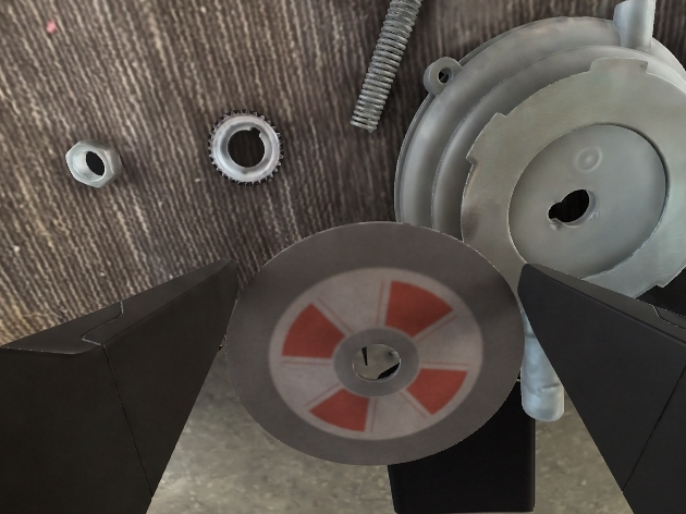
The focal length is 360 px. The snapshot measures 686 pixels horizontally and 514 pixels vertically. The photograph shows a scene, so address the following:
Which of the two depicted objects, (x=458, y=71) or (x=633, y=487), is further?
(x=458, y=71)

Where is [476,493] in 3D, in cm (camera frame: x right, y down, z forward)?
(21.6, 38.1, 58.5)

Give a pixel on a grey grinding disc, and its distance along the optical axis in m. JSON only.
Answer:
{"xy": [342, 285], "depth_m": 0.109}

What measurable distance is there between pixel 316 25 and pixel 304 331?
0.430 ft

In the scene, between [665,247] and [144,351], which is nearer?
[144,351]

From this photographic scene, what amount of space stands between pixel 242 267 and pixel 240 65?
0.317ft

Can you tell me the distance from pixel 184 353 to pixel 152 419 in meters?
0.014

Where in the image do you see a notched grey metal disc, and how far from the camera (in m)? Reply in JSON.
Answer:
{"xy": [634, 87], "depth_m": 0.122}

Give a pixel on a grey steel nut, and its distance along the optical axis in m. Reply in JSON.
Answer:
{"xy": [98, 170], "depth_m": 0.178}

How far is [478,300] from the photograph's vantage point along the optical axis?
110mm

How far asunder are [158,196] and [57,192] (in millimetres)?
48

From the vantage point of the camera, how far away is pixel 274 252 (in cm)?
18.8

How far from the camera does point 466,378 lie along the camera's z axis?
0.403ft

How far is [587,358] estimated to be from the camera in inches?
3.18

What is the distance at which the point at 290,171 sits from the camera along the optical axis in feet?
0.575

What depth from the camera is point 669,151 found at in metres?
0.129

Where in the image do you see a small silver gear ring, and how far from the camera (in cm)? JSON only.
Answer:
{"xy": [253, 159], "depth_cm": 17.2}

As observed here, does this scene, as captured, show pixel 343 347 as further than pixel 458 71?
No

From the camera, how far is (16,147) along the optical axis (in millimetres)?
174

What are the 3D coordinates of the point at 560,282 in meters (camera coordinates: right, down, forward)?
(0.055, 0.006, 0.089)

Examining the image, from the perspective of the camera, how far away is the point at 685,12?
14.5 centimetres
